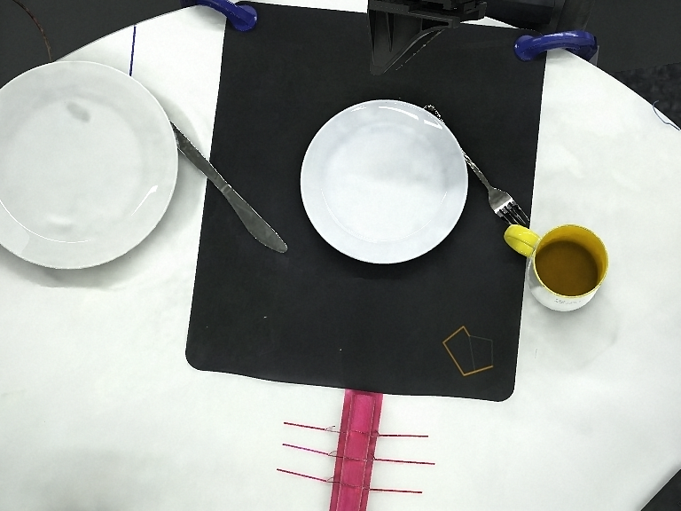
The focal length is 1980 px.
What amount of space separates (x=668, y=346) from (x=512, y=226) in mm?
227

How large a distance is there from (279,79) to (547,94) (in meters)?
0.308

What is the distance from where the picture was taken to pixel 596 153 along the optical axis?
226.3 cm

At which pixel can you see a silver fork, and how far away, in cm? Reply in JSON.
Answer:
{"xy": [497, 199], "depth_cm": 225.1}

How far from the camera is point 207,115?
228.1 centimetres

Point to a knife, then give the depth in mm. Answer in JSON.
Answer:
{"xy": [239, 204], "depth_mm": 2257}

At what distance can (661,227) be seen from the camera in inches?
88.43

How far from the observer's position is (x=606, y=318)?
7.316 feet

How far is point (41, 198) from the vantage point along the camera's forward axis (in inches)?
88.85

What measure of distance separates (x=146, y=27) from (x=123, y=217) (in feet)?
0.747

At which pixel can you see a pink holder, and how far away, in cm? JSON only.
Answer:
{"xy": [346, 486], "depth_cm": 217.6}

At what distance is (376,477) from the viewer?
220.5 centimetres

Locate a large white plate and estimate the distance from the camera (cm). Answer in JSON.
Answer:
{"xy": [98, 202], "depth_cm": 225.5}

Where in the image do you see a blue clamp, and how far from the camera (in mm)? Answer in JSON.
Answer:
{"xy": [578, 43], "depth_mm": 2288}

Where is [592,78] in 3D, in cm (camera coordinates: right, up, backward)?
(29.0, 20.3, -227.8)

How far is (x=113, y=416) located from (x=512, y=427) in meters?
0.448

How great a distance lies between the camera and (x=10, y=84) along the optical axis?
2.264 metres

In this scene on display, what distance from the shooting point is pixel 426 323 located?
223.1 cm

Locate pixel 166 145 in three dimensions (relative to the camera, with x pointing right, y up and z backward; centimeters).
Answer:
(-19.8, 12.5, -225.4)
